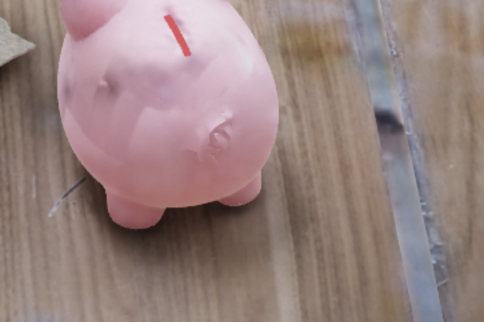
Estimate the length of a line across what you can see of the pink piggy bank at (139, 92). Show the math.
Actual span ≈ 11.9 cm
Opposite edges: (60, 112), (267, 62)
Apparent span = sqrt((267 - 60)^2 + (112 - 62)^2) = 213 px
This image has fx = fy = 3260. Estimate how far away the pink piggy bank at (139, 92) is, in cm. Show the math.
Depth = focal length * actual span / apparent span = 3260 * 11.9 / 213 = 182.1 cm
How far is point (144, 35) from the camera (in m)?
1.80
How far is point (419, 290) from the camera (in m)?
1.81
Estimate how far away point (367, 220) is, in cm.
185.3
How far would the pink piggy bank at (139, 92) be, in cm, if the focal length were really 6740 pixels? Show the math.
Depth = focal length * actual span / apparent span = 6740 * 11.9 / 213 = 376.6 cm
